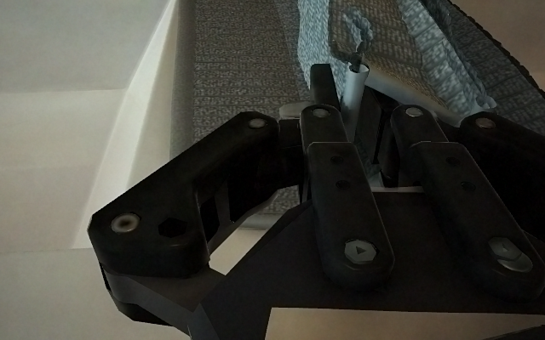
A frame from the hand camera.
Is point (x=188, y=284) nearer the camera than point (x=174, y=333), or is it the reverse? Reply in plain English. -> That's point (x=188, y=284).
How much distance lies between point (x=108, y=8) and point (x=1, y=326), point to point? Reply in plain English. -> Estimated: 14.5 in.
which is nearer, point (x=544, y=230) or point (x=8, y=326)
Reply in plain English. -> Point (x=544, y=230), by the look of it.
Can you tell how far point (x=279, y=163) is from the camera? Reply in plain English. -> Its depth is about 4.7 in.
